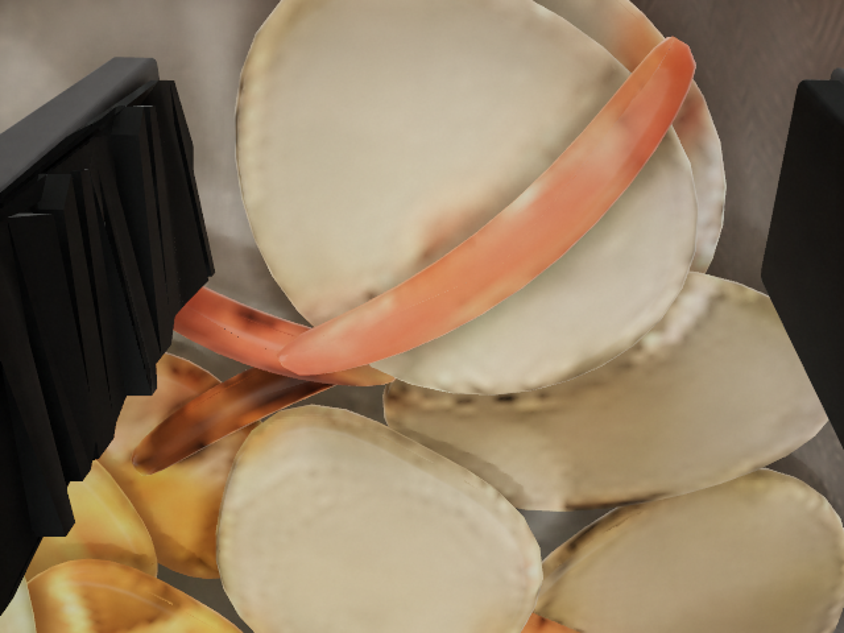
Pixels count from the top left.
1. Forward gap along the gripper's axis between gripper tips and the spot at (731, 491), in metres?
Approx. 0.015 m.
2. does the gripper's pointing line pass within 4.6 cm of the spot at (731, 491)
Nope
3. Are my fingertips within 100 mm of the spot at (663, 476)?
Yep
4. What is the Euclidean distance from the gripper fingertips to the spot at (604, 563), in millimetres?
The spot at (604, 563) is 61 mm away.
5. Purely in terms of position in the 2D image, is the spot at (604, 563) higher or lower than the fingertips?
In the 2D image, the spot at (604, 563) appears lower than the fingertips.
